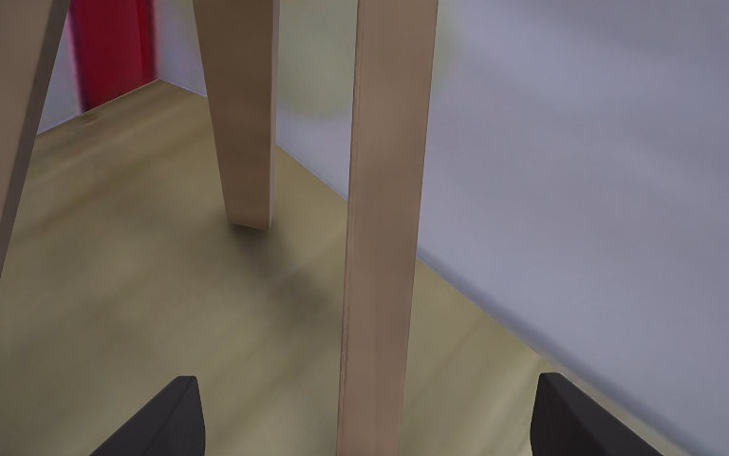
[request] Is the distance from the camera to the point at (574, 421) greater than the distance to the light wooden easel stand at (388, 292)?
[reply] no
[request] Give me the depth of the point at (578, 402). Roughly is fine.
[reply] roughly 0.09 m
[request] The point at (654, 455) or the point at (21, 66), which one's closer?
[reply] the point at (654, 455)
